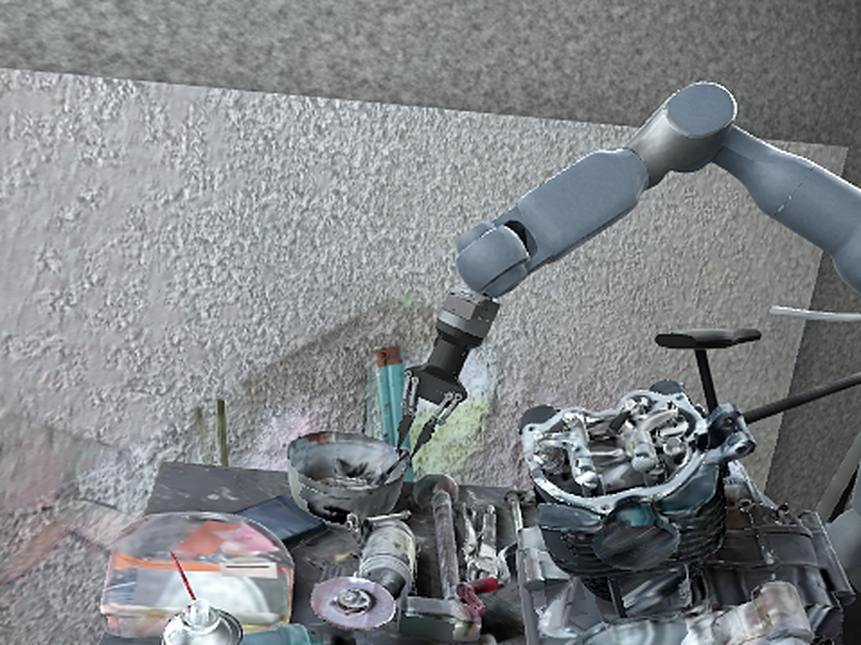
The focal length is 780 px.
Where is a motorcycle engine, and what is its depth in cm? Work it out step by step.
Position in the image: (612, 606)
Opposite edges: (521, 602), (828, 539)
Size in the image = √((828 - 521)² + (602 - 539)²) = 313 px
Real size ≈ 31.0 cm
Distance from the camera = focal length · real size / size in the image = 780 · 31.0 / 313 = 77.3 cm
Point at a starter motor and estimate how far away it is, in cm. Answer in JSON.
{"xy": [385, 556], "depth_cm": 96.1}
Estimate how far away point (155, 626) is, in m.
0.862
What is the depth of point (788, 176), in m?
1.054
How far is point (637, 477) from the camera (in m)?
0.668
